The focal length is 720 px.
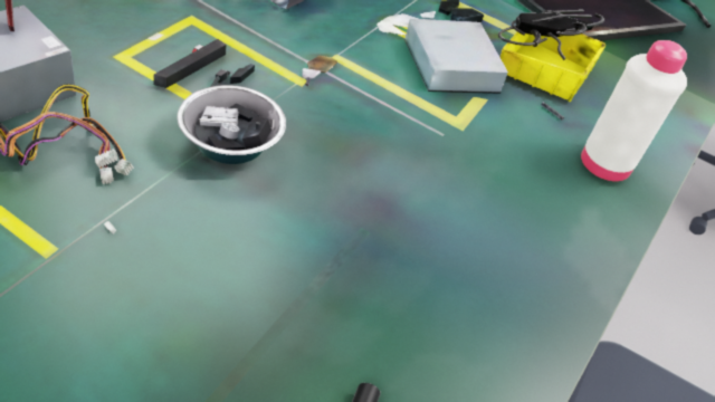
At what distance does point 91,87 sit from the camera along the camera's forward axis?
1164mm

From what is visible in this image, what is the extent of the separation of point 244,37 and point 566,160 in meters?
0.626

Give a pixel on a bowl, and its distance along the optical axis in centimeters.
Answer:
[228,94], 114.5 centimeters

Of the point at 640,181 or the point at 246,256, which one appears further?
the point at 640,181

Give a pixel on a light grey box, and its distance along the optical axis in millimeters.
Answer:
(470,58), 1331 millimeters

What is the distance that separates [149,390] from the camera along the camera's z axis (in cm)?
82.0

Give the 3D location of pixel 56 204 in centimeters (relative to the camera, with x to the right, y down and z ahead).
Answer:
(-41.1, 0.5, 98.4)

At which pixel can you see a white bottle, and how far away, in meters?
(620, 121), 1.152 meters

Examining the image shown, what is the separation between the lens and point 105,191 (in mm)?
1016

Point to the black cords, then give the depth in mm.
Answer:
(542, 22), 1412 mm

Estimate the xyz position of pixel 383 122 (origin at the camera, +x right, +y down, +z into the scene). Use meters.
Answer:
(0.045, -0.135, 1.234)

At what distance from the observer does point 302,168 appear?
112.0 cm

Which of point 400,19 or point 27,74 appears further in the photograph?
point 400,19

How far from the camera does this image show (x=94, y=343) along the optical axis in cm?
84.9

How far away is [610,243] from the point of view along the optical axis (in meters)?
1.122

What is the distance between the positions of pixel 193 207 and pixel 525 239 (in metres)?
0.496

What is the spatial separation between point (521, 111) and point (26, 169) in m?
0.839

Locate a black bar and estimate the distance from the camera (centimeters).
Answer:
[198,58], 122.8 centimeters

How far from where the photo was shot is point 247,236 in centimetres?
100.4

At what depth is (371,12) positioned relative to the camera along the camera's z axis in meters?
1.477

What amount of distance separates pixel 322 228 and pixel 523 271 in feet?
0.982

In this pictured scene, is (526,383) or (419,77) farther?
(419,77)
